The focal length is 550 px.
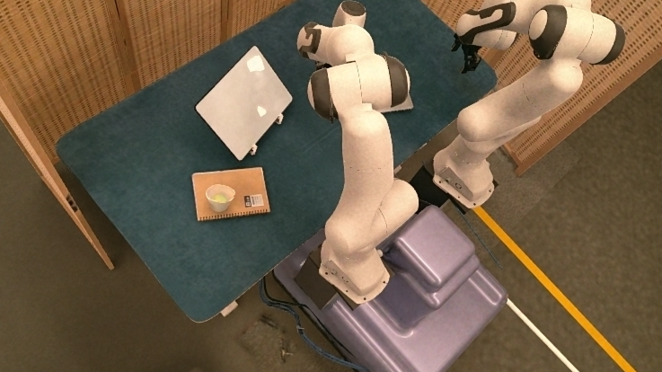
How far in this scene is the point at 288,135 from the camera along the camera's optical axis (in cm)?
177.8

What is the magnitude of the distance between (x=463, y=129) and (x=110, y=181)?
101.9 cm

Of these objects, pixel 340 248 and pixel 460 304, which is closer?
pixel 340 248

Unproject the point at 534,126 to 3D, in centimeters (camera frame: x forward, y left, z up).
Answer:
(253.5, -93.6, 27.5)

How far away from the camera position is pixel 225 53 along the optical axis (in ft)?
6.089

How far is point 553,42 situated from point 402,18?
36.95 inches

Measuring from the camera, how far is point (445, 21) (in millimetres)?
2548

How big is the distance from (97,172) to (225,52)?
0.585 metres

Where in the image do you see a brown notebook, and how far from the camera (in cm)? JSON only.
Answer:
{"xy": [248, 189], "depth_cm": 166.5}

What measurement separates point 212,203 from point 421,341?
0.918 meters

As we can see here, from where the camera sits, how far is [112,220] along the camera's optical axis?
155.5 centimetres

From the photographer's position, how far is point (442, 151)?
1.804 metres

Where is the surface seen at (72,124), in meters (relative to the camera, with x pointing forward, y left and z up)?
(2.182, 1.033, 0.246)

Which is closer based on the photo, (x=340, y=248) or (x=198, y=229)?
(x=340, y=248)

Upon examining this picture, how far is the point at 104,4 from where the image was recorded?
6.060ft

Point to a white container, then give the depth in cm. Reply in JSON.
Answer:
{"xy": [216, 191], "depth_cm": 161.3}

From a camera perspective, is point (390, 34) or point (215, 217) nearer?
point (215, 217)

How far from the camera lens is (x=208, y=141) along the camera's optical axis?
5.621 feet

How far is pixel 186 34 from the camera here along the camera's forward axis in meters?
2.323

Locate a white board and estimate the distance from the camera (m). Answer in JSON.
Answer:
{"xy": [249, 83], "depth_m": 1.669}
